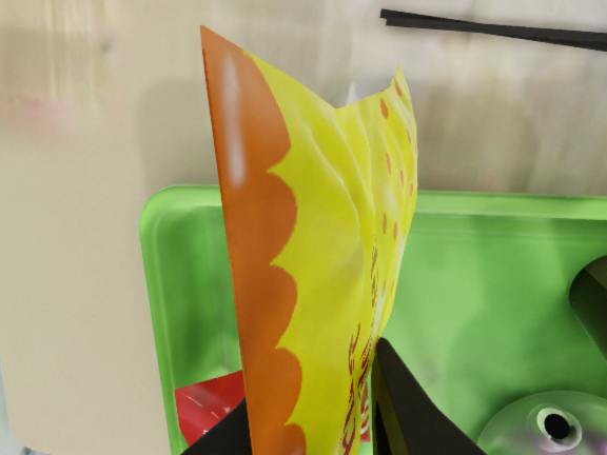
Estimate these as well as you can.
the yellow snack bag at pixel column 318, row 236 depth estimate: 2 in
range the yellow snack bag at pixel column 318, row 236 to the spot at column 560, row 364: 12 in
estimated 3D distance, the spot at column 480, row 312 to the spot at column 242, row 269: 10 in
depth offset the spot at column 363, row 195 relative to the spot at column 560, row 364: -8 in
